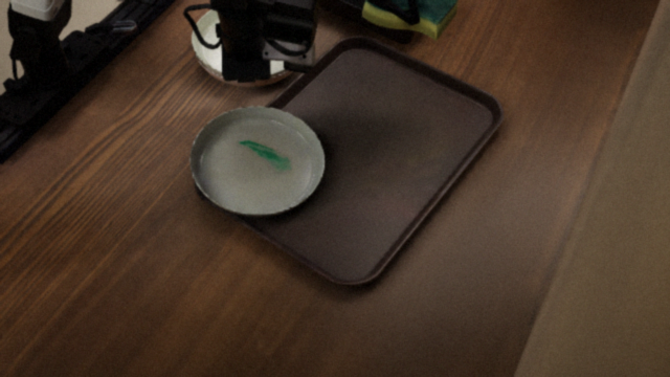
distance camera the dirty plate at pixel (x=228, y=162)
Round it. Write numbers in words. one hundred two centimetres
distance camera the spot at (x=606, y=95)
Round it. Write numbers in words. one hundred thirteen centimetres
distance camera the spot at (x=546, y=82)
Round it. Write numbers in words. one hundred fifteen centimetres
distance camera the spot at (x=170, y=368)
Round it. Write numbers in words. eighty-five centimetres
